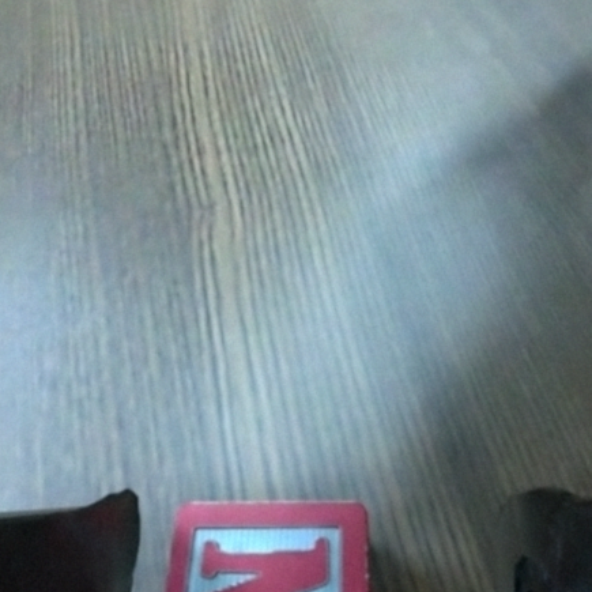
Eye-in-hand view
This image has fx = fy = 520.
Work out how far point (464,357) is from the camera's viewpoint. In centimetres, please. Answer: About 12.4 cm.
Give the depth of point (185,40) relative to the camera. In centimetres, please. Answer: About 20.7 cm.
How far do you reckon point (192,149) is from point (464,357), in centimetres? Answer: Just about 10.7 cm.
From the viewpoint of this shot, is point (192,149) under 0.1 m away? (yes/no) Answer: no
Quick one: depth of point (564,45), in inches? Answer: Roughly 7.6 in from the viewpoint.
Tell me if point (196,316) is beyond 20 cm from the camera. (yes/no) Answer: no
